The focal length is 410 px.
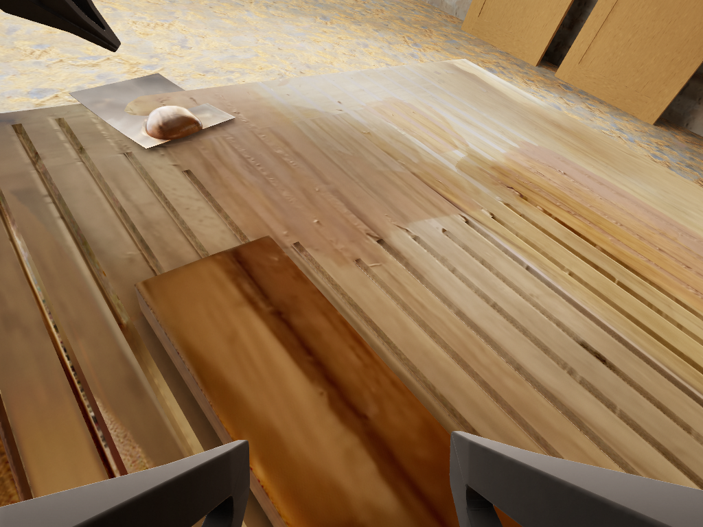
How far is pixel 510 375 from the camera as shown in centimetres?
25.5

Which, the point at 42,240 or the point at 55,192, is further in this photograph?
the point at 55,192

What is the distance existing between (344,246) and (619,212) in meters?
0.310

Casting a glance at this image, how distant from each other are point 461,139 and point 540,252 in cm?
18.2

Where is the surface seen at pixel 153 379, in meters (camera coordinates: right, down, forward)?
(-0.102, 0.060, 0.212)

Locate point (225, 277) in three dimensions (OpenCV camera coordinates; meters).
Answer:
(-0.073, 0.008, 0.237)

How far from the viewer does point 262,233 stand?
30.0 centimetres

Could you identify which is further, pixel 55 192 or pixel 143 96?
pixel 143 96

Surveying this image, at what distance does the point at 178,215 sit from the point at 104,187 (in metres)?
0.062

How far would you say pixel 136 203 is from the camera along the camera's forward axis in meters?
0.296

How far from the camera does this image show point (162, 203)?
0.304 metres

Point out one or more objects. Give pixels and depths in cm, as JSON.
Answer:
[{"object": "large rectangular plate", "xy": [110, 101], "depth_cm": 38.0}]

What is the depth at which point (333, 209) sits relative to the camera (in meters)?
0.336

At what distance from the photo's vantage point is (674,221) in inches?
17.11

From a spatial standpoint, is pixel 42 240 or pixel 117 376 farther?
pixel 42 240

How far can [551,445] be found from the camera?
228 mm

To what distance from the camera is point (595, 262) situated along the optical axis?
0.356 m
